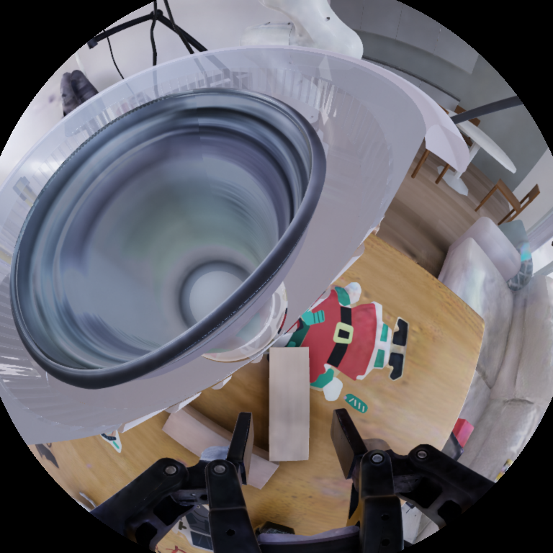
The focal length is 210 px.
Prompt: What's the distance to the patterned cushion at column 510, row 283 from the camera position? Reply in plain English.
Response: Approximately 77.4 centimetres.

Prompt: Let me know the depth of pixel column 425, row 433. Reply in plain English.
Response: About 10.2 centimetres.

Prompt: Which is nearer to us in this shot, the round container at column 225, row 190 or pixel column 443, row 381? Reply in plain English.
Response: The round container at column 225, row 190, it seems.

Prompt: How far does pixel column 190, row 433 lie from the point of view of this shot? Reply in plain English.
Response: Estimated at 9.7 centimetres.

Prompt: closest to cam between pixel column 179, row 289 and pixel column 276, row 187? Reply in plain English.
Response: The closer one is pixel column 276, row 187.

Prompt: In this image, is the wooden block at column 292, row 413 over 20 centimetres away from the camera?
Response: no

